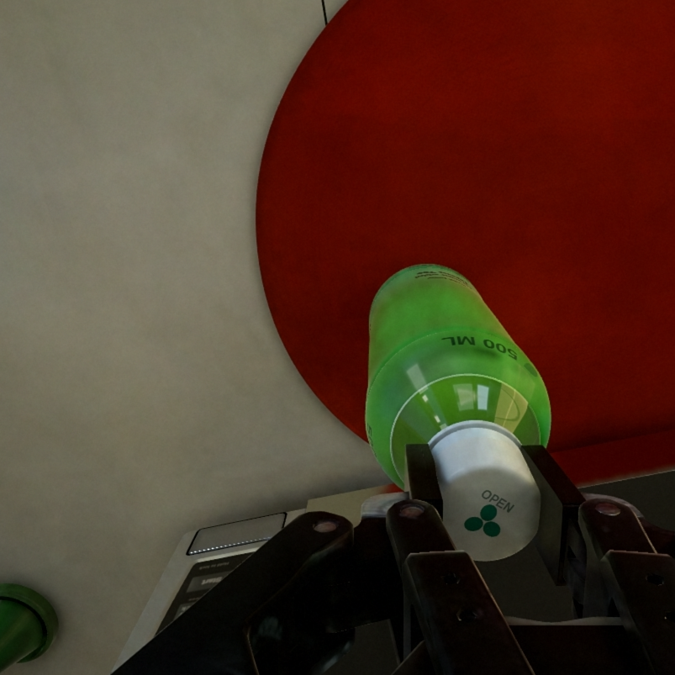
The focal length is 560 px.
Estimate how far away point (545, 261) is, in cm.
36.6
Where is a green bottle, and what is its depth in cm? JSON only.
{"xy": [448, 364], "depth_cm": 18.1}
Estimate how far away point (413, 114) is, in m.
0.343
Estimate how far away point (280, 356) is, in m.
0.390
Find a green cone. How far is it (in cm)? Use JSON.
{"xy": [9, 627], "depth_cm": 42.5}
